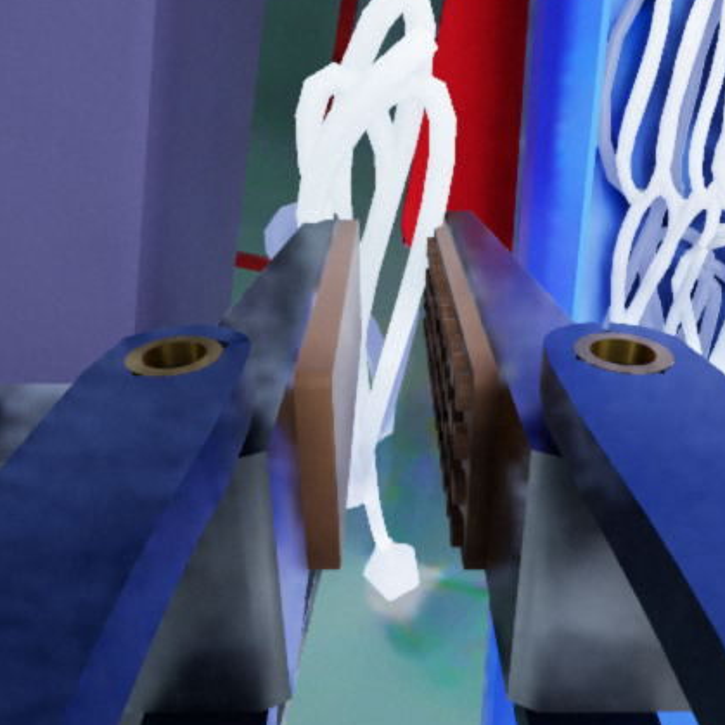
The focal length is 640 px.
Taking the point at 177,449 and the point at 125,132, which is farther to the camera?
the point at 125,132

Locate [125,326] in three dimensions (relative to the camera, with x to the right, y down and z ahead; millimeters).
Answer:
(-75, -12, 205)

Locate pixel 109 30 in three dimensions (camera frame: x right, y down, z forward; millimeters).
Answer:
(-69, -91, 172)

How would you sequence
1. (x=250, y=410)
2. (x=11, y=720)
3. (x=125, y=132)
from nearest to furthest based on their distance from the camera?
(x=11, y=720) → (x=250, y=410) → (x=125, y=132)

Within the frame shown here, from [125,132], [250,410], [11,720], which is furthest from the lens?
[125,132]

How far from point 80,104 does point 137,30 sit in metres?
0.026

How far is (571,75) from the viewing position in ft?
0.447

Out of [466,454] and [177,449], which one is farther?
[466,454]

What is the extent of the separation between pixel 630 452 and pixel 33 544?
0.085ft

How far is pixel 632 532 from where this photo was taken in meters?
0.027

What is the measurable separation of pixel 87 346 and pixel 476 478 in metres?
0.181

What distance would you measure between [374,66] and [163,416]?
2.28 inches

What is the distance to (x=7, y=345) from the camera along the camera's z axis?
8.24 inches

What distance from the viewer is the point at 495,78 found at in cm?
21.6

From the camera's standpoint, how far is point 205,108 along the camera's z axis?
0.690ft

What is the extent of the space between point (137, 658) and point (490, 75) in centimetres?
22.7

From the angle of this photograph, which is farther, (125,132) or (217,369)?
(125,132)

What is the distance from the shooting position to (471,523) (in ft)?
0.182

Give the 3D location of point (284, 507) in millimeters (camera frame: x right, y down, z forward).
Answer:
(-5, 10, 46)

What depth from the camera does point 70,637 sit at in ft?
0.071

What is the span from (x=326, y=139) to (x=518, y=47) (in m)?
0.162

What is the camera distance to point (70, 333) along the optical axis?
20.5 centimetres

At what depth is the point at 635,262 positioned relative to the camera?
0.221m
